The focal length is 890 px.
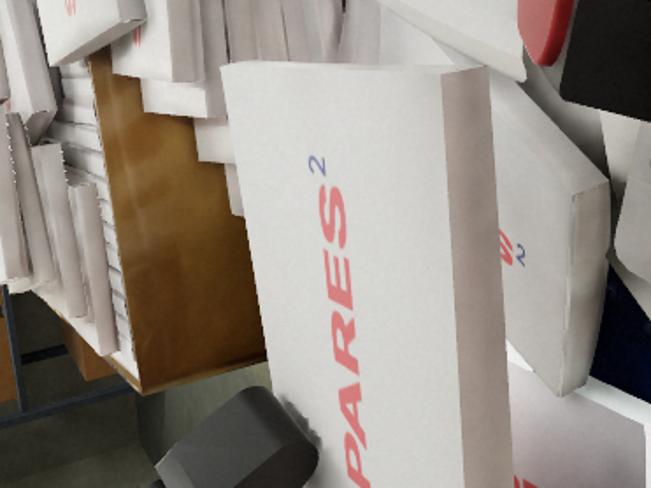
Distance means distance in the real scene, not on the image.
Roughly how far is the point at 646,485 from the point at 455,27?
0.724 feet

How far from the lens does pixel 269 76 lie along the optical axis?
31.7cm

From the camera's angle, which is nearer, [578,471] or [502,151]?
[502,151]

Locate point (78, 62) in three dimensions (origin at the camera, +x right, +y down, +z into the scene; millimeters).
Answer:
(-185, -136, 646)

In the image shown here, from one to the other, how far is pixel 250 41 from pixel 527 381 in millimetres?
250

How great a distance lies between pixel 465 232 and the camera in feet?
0.809

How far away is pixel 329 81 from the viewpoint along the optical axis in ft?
0.930

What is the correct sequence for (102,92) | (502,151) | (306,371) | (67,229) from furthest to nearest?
(67,229) → (102,92) → (502,151) → (306,371)

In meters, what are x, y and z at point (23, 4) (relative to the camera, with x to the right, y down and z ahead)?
(-0.236, -0.187, 0.670)

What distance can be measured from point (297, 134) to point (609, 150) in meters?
0.126

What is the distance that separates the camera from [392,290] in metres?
0.277

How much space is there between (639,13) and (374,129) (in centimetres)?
14.1

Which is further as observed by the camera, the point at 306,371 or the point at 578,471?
the point at 578,471

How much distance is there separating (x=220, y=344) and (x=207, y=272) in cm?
5.9

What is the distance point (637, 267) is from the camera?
0.337 metres

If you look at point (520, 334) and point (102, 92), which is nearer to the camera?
point (520, 334)

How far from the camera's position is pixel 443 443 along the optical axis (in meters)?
0.272

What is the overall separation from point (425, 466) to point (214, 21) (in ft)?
1.063

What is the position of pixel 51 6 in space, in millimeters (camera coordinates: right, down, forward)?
(-192, -167, 602)

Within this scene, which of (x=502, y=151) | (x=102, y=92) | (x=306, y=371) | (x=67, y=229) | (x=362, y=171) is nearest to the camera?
(x=362, y=171)

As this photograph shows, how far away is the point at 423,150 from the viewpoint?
247mm

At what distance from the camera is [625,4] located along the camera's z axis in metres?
0.128

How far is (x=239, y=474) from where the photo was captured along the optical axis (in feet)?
1.131
